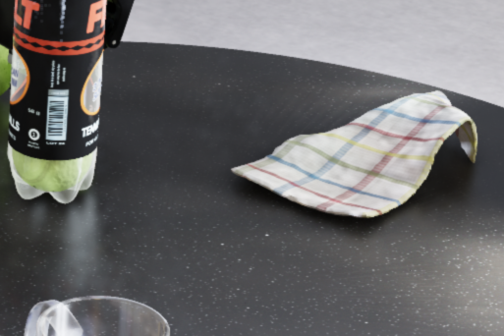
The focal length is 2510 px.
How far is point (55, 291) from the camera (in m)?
1.96
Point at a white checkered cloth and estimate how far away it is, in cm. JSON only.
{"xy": [396, 145], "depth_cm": 219.6}
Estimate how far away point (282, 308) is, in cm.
195.7
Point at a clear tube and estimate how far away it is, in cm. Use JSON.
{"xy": [58, 12], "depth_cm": 202.6}
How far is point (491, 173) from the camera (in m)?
2.21
